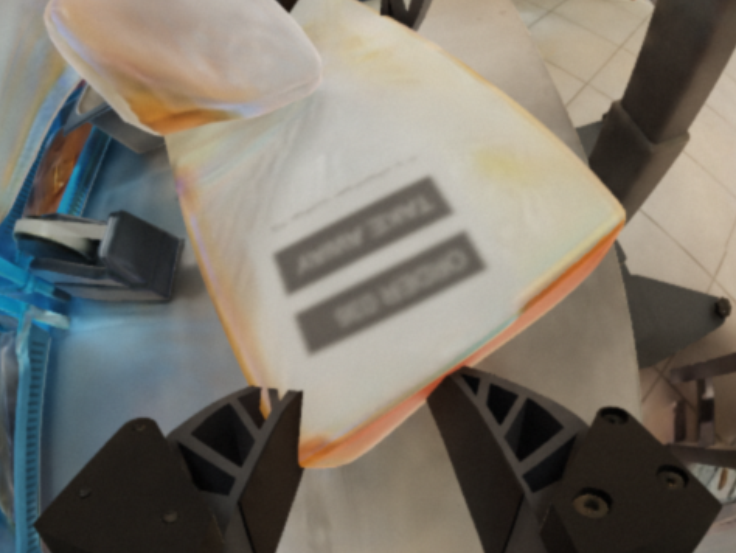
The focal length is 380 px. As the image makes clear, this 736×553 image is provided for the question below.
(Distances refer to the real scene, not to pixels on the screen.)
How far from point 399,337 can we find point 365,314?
0.010m

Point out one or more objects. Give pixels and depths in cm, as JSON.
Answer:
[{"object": "white takeaway package", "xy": [320, 159], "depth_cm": 10.9}, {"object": "black tape dispenser", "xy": [109, 249], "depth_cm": 23.0}, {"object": "blue plastic basket rack", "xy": [28, 507], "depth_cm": 21.6}]

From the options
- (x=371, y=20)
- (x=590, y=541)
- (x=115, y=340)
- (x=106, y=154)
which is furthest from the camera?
(x=106, y=154)

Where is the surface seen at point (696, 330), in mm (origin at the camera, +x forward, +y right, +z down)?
(829, 978, 165)

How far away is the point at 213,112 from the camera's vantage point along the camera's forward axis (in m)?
0.070

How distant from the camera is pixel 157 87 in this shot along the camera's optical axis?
0.055 m

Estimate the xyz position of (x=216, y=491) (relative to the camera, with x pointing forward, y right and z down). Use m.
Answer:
(0.062, -0.029, 0.042)

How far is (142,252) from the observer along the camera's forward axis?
0.852ft

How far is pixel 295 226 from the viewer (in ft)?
0.345

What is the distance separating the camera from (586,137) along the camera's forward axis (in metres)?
1.105

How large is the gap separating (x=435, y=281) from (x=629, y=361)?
0.197 metres

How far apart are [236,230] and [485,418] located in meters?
0.084

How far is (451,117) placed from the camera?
4.23 inches

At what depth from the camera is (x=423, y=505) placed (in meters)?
0.204

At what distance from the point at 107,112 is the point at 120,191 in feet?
0.332

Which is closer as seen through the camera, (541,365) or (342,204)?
(342,204)

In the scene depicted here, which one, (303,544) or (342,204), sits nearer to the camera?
(342,204)

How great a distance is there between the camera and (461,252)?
0.094 m
